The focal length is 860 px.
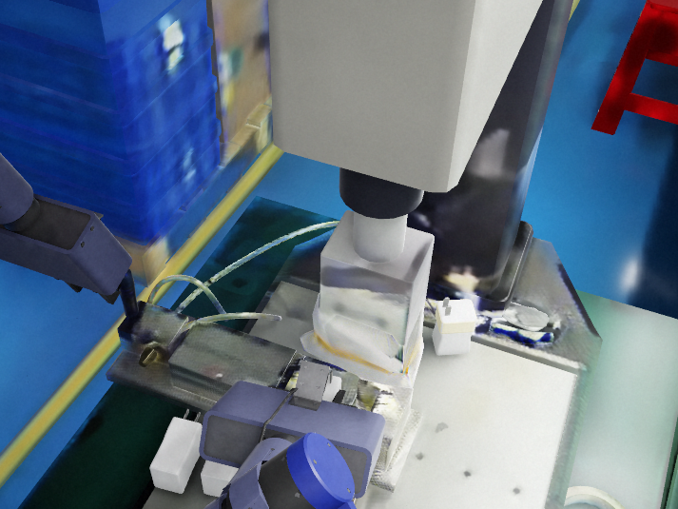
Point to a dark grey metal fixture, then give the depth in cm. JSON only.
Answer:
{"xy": [162, 371], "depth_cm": 98.9}

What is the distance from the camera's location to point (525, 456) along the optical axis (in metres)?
0.936

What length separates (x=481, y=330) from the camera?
1073 mm

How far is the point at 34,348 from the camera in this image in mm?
2206

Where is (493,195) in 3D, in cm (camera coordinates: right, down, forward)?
(17.2, -6.5, 95.5)

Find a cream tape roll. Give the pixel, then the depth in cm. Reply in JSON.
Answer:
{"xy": [588, 492], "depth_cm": 98.5}

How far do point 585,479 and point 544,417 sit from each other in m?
0.114

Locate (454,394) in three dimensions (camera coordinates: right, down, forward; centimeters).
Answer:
(13.2, 16.0, 99.0)

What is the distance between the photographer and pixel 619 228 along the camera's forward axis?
2568mm

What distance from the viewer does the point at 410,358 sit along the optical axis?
78.7 cm

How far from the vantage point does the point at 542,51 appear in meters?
0.823

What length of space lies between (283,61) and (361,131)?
0.068 m

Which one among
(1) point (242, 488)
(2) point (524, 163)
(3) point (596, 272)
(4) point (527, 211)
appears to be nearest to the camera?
(1) point (242, 488)

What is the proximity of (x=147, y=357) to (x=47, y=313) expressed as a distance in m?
1.425

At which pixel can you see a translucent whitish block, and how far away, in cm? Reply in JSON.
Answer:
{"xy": [353, 338], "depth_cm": 77.4}

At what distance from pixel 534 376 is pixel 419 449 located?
0.173m

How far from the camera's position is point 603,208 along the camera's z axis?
8.621 feet

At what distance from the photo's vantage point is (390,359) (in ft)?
2.494

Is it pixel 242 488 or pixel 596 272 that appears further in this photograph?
pixel 596 272

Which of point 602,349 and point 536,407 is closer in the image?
point 536,407
